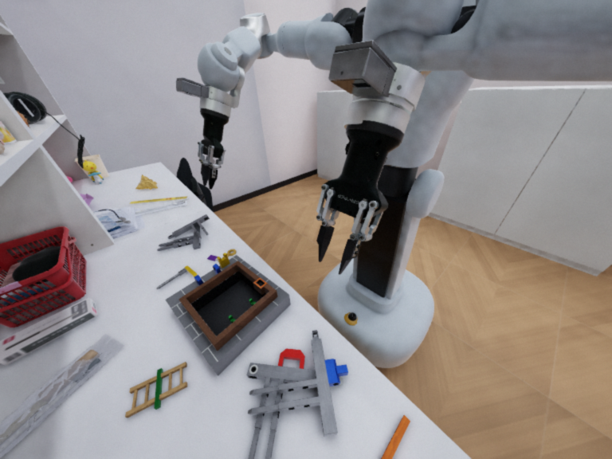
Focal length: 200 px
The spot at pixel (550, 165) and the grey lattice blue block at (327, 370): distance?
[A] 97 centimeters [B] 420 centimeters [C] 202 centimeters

C

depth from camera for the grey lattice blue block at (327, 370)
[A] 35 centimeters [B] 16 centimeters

A

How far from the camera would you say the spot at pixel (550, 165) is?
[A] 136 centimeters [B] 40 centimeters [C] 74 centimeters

A

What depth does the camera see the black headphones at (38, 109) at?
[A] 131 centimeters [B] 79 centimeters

B

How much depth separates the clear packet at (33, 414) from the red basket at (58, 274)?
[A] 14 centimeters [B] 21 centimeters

A

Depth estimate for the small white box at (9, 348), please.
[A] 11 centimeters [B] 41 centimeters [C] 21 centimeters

B

